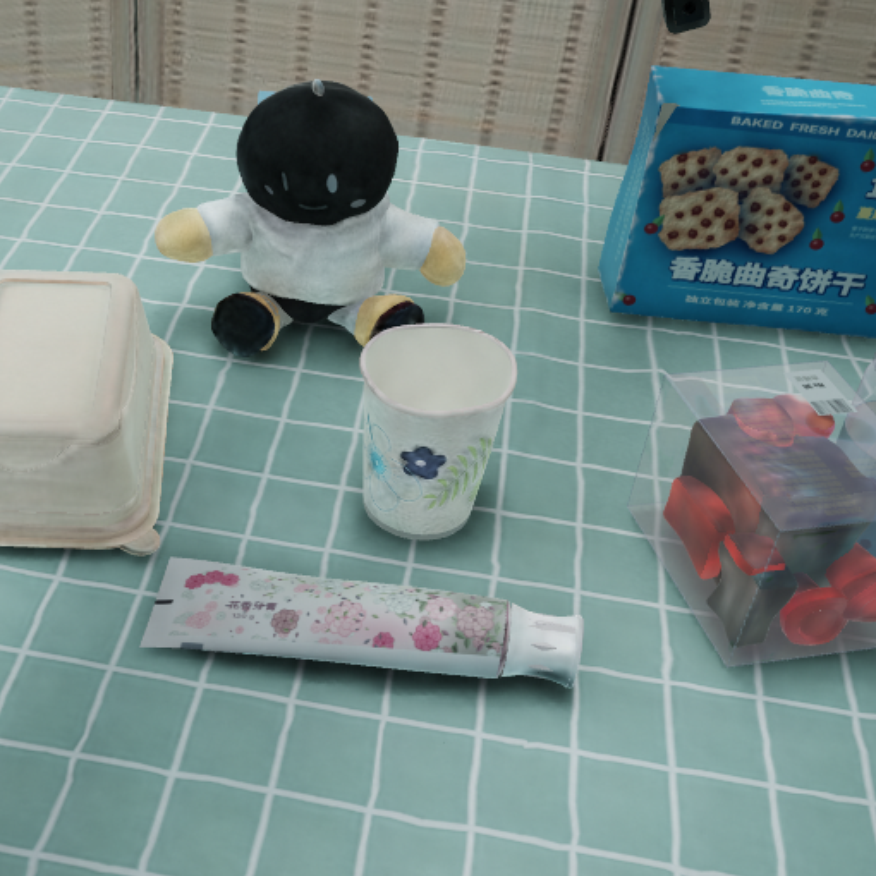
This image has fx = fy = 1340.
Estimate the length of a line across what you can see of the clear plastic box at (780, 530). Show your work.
Physical size: about 13.5 cm
Edges: (766, 366), (791, 659)
Size in the image = sqrt((791 - 766)^2 + (659 - 366)^2) = 294 px
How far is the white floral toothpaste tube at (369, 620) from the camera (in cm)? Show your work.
Physical size: about 15.6 cm
Edges: (154, 601), (509, 633)
Size in the image = sqrt((509 - 154)^2 + (633 - 601)^2) = 356 px
Distance = focal length * physical size / size in the image = 1340 * 15.6 / 356 = 58.7 cm
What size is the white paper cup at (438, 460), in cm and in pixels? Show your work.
Physical size: about 10.3 cm
Edges: (438, 322), (438, 538)
Size in the image = 538 - 322 = 216 px
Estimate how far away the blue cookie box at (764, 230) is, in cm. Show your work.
Physical size: about 14.2 cm
Edges: (755, 326), (779, 77)
Size in the image = sqrt((779 - 755)^2 + (326 - 77)^2) = 250 px
Distance = focal length * physical size / size in the image = 1340 * 14.2 / 250 = 76.1 cm
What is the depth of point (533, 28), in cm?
129.7
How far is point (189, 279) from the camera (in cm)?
81.6
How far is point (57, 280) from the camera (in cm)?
70.1
